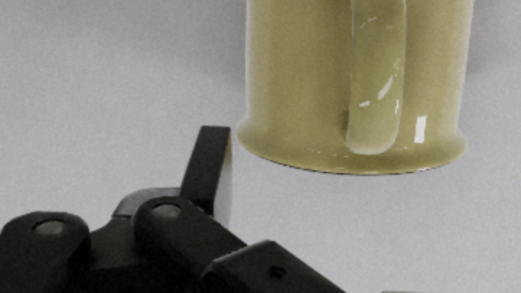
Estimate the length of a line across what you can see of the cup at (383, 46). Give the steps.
True size ≈ 8.2 cm
Edges: (245, 38), (467, 51)
Size in the image = √((467 - 245)² + (51 - 38)²) = 222 px
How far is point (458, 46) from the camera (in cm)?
23.9
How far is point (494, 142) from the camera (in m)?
0.329
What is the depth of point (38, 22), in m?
0.312
